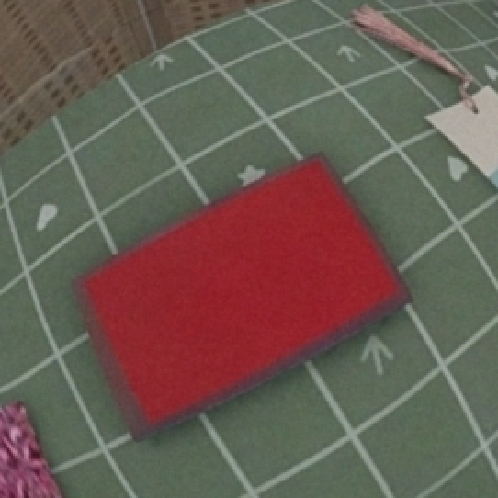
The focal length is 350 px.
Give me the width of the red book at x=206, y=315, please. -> roughly 7.2 cm
